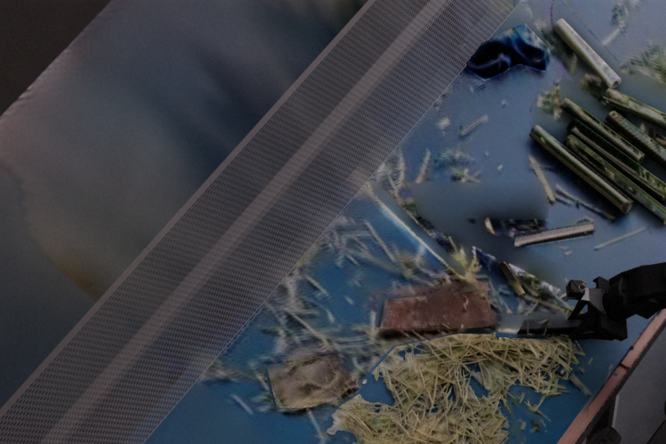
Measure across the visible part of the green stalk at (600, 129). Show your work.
Physical size: about 18.7 cm
Opposite edges: (562, 101), (642, 161)
Size in pixels = sqrt((642 - 562)^2 + (161 - 101)^2) = 100 px
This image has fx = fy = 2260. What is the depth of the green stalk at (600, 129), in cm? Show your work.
Depth = focal length * physical size / size in pixels = 2260 * 18.7 / 100 = 422.6 cm
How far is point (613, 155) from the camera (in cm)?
409.8
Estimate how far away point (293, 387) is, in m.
3.87
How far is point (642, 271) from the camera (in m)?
3.80
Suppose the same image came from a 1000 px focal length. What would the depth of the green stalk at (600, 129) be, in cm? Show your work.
Depth = focal length * physical size / size in pixels = 1000 * 18.7 / 100 = 187.0 cm
